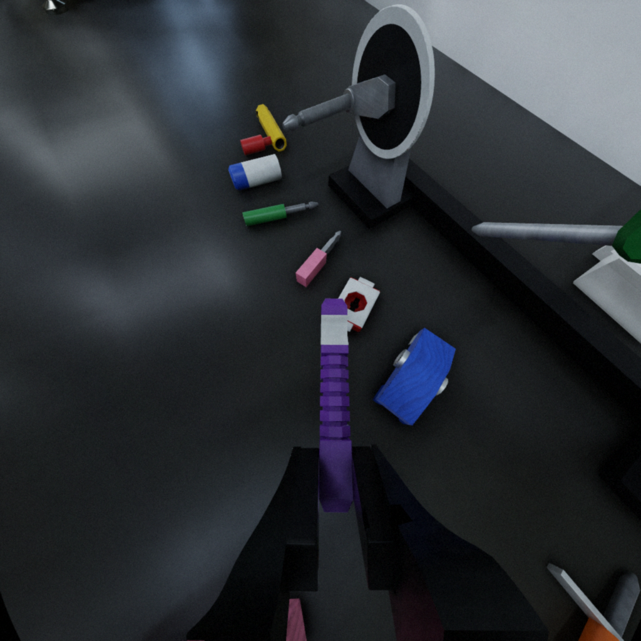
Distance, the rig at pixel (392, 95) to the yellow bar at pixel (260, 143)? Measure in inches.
~7.1 inches
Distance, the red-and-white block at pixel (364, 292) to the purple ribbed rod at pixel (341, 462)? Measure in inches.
~5.7 inches
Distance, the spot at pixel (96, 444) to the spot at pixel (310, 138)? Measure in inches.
~15.8 inches
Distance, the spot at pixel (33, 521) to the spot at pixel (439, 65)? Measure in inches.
~29.0 inches
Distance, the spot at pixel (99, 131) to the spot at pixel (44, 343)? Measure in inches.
~11.6 inches
